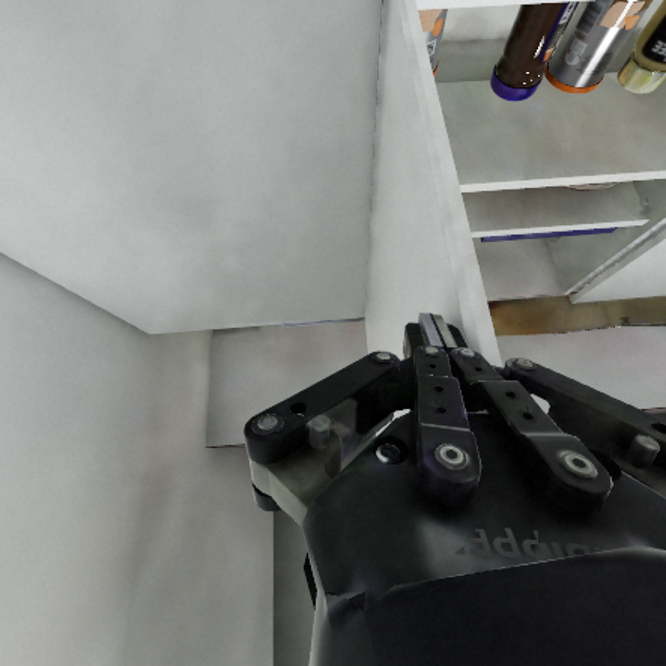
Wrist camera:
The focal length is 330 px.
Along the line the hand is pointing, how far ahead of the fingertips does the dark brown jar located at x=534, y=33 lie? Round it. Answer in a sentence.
Along the gripper's pointing direction, the dark brown jar located at x=534, y=33 lies ahead of the fingertips by 36 centimetres.
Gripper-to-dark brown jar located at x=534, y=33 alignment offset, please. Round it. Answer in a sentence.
In the plane perpendicular to the gripper's axis, the tool must move to align with the dark brown jar located at x=534, y=33 by 16 centimetres to the right and 22 centimetres up.
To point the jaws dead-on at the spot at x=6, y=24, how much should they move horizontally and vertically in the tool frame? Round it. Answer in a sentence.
To center the spot at x=6, y=24 on the tool axis, the gripper moves 33 centimetres to the left and 18 centimetres up.
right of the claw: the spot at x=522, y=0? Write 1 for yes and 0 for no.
1
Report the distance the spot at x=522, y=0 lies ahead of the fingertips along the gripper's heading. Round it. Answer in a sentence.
The forward distance from the fingertips along the gripper's pointing direction to the spot at x=522, y=0 is 25 centimetres.
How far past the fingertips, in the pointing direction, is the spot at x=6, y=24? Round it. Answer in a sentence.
Depth-wise, along the approach, the spot at x=6, y=24 lies in front of the fingers by 18 centimetres.
